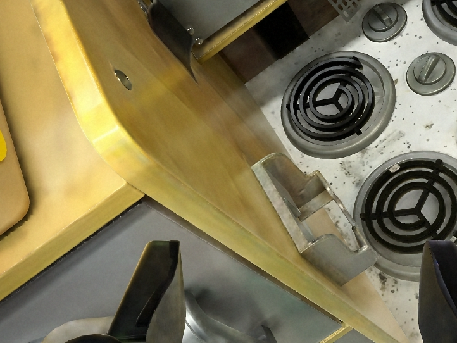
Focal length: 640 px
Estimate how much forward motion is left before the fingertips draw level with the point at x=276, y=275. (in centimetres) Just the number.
15.4
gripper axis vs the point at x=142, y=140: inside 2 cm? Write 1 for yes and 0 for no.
0
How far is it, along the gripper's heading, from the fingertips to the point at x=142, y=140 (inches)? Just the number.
3.1
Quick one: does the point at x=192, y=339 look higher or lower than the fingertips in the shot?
lower
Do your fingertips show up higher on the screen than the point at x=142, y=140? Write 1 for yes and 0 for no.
0
